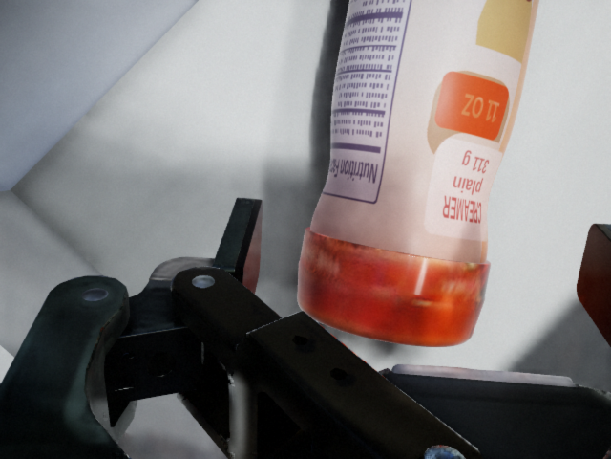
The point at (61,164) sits 27 cm from the camera.
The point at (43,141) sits 24 cm from the camera.
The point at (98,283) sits 11 cm from the camera.
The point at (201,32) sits 27 cm from the camera.
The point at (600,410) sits 9 cm from the camera.
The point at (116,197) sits 27 cm from the camera.
